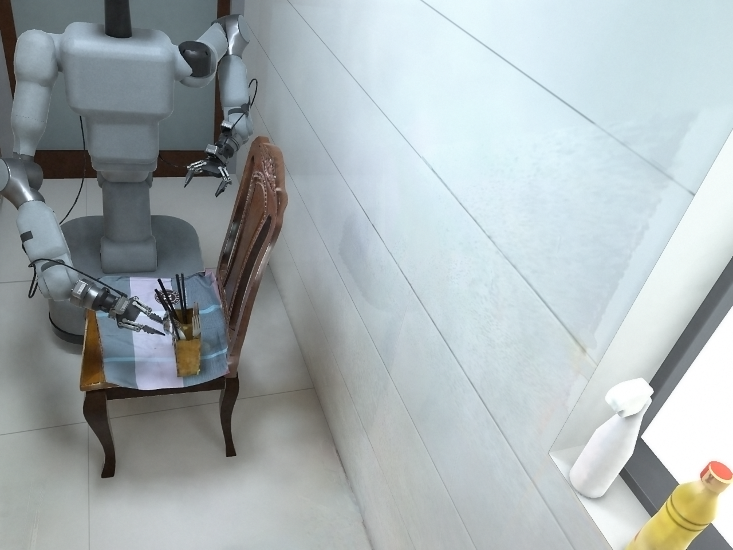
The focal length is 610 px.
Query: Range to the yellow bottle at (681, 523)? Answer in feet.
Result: 2.7
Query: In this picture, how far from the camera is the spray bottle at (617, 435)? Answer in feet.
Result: 3.0
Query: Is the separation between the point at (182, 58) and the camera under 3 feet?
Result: no
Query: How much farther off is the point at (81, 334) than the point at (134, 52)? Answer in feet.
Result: 1.8
